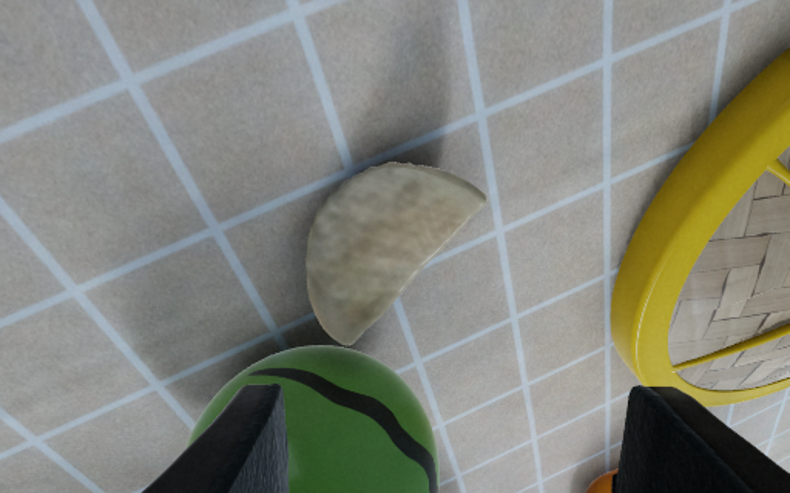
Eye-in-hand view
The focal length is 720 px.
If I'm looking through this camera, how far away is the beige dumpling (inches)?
7.6 inches
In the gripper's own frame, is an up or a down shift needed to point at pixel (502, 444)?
down
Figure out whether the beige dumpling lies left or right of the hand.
left
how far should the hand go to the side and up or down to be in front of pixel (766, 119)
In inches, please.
right by 4.1 inches; up by 0.8 inches
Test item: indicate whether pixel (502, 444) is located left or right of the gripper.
right
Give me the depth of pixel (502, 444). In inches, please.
12.8 inches
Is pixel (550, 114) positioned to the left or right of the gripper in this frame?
right
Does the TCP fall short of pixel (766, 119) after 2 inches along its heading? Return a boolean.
true
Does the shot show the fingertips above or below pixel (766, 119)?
below
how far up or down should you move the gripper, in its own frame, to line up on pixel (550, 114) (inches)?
up by 1.0 inches
